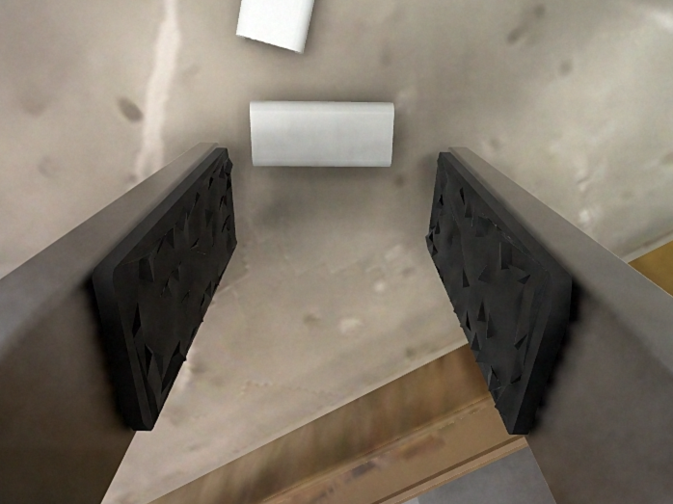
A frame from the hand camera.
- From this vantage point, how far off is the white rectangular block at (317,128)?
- About 9.6 centimeters.
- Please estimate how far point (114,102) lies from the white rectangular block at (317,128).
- That's roughly 4.6 centimeters.
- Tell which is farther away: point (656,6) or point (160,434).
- Point (160,434).
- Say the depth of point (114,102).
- 9.6 centimeters from the camera.
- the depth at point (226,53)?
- Its depth is about 9.4 centimeters.
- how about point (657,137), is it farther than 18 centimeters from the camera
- No.
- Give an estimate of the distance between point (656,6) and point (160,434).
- About 16.7 centimeters, straight-line.
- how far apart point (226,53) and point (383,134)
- I get 3.9 centimeters.
